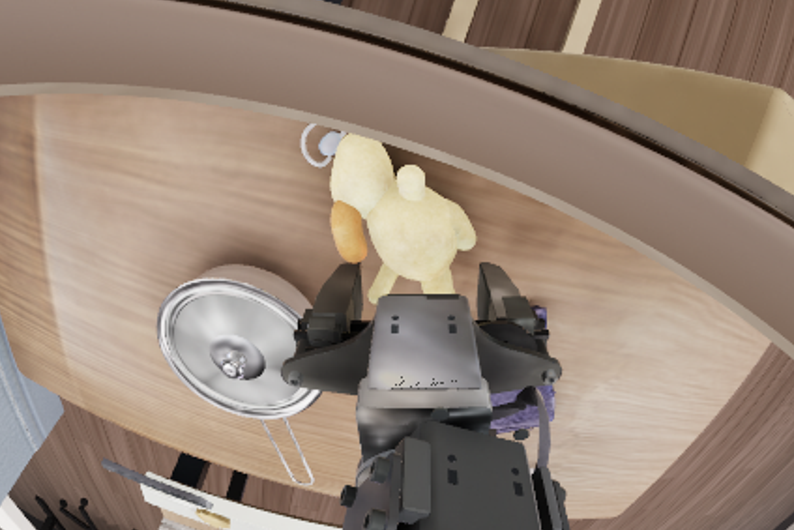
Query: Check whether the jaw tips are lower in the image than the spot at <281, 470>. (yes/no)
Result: no
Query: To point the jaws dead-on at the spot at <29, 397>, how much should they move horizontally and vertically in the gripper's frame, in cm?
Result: left: 40.7 cm, down: 17.5 cm
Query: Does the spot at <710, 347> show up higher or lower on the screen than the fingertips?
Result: lower
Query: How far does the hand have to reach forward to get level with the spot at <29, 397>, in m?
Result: about 0.013 m
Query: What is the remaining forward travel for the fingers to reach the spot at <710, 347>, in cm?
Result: about 2.5 cm
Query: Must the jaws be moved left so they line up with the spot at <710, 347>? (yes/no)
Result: no
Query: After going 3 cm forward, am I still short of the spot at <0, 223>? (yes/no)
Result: no
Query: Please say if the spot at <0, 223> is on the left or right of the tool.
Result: left
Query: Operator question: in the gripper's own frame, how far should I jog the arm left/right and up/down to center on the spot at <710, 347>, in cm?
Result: right: 22.0 cm, down: 8.4 cm
